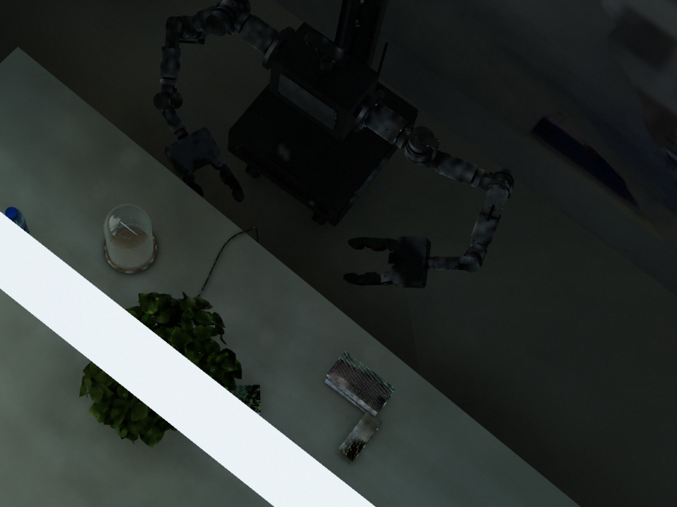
what is distance of the spot at pixel (257, 374) to the camera
(1) 14.4 feet
(2) 23.6 feet
(3) 8.8 feet
(4) 5.4 feet
-> 1
I'm wondering how far the rectangular container at (365, 389) is from the small rectangular block at (361, 436).
(1) 0.3 feet
(2) 0.5 feet
(3) 0.1 feet
(4) 1.0 feet
-> 2
What distance separates the small rectangular block at (361, 436) from the camera?
(1) 9.2 feet
(2) 14.1 feet
(3) 5.9 feet
-> 2
Judge whether the clear dome cover at (128, 240) lies more than 7 feet away from the camera.
(1) No
(2) Yes
-> 2
Is the rectangular container at (365, 389) nearer than 7 feet to the camera or not?
(1) No
(2) Yes
-> 1
How far away from the viewer does the spot at pixel (16, 94) sit?
(1) 24.0 feet
(2) 15.2 feet
(3) 9.6 feet
(4) 38.0 feet
-> 2
